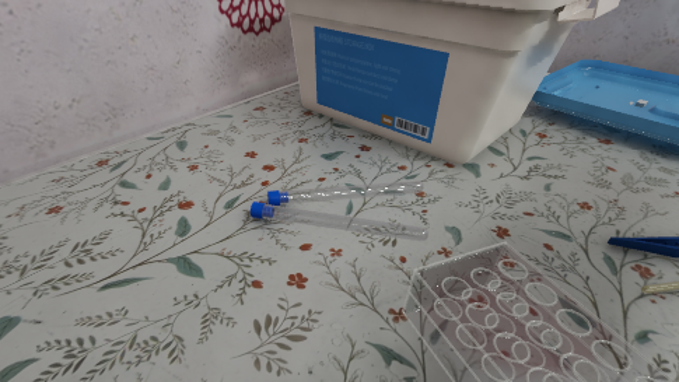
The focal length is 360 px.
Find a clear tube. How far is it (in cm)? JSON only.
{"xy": [384, 189], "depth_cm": 36.0}
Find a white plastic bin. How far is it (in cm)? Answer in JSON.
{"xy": [374, 69], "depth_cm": 42.5}
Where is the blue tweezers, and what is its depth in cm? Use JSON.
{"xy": [669, 246], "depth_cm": 29.7}
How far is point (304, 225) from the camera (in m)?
0.33
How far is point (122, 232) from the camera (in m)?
0.33
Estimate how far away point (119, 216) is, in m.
0.34
